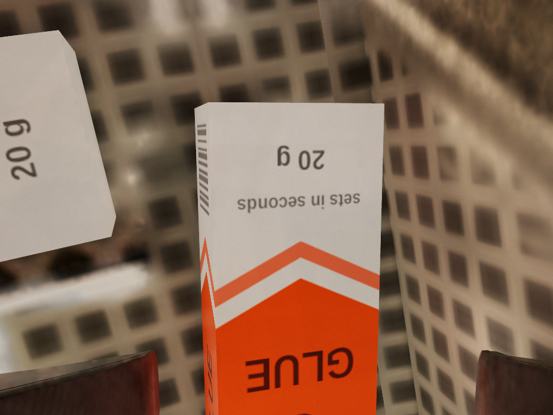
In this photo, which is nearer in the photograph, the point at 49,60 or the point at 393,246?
the point at 49,60

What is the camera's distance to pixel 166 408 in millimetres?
122

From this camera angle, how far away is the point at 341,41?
0.119m

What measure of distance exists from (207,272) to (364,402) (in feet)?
0.158

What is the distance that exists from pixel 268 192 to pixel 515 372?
0.053m

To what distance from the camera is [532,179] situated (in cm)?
7.4

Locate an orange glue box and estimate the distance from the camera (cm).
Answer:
[266, 173], 9.6 cm

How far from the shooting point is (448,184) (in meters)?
0.097

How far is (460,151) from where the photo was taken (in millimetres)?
91

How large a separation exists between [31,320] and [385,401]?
0.100 metres

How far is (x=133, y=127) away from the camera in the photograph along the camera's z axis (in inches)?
4.30

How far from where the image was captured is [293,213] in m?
0.099

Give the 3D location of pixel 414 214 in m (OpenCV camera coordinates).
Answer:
(0.033, 0.002, 0.114)

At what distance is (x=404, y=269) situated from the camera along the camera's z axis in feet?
0.415

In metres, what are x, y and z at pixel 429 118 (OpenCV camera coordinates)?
(0.032, -0.018, 0.098)

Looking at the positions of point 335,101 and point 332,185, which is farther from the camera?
point 335,101

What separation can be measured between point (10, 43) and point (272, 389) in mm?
84

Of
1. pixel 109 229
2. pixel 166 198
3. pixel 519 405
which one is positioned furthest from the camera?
pixel 166 198
